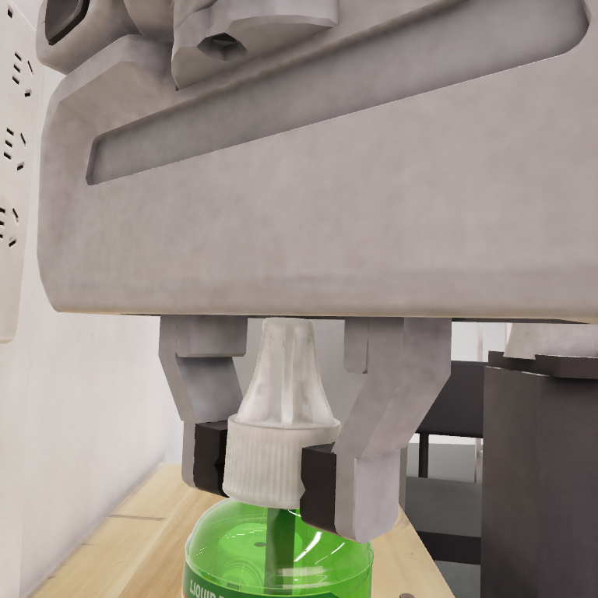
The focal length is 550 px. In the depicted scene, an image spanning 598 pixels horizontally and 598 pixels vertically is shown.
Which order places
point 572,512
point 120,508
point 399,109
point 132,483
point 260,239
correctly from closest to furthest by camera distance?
1. point 399,109
2. point 260,239
3. point 572,512
4. point 120,508
5. point 132,483

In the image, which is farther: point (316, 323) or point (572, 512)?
point (316, 323)

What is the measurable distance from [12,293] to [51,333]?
0.435 ft

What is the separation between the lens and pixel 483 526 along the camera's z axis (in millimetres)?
599

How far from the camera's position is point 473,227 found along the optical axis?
88mm

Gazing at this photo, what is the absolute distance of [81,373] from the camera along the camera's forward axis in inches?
19.19

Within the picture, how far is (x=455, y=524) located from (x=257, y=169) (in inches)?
48.52

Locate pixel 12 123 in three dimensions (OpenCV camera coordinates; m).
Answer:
(-0.152, -0.093, 0.291)

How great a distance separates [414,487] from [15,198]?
138.3cm

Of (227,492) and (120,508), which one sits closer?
(227,492)

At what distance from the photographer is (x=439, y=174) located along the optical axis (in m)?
0.093

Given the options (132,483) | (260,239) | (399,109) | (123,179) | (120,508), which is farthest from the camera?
(132,483)

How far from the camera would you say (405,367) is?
0.342ft

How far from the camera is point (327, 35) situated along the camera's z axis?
112mm

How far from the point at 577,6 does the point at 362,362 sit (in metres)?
0.069

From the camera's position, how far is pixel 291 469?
0.121 meters

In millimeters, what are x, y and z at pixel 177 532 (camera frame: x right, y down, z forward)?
(-114, 219, 515)

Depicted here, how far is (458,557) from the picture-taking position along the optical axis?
1117mm

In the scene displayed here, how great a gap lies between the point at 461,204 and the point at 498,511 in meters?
0.553

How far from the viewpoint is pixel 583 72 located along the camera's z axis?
0.080 m

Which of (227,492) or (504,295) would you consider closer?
(504,295)

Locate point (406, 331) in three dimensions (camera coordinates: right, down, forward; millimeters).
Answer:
(20, 6, 105)
